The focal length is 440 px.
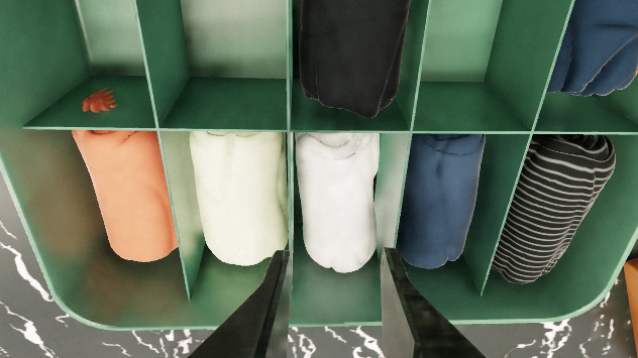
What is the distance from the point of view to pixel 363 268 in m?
0.29

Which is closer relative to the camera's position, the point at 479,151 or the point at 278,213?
the point at 479,151

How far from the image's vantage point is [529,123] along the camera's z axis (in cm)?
21.3

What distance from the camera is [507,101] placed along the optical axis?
236mm

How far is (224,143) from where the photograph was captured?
8.82 inches

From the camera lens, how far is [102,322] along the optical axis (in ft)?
0.82

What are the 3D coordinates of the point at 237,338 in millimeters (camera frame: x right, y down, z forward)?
(-24, 48, 135)

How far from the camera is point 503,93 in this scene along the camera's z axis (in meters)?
0.24

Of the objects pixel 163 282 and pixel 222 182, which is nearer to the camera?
pixel 222 182

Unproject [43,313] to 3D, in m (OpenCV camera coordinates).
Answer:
(-0.221, 0.107, 0.366)

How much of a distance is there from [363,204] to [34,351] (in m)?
0.33

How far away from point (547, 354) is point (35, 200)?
0.44 m

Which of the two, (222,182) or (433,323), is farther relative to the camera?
(222,182)

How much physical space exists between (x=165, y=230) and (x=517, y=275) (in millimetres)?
210

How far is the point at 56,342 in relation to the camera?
38.6 centimetres

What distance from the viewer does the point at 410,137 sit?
0.691 ft

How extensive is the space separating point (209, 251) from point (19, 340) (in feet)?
0.71
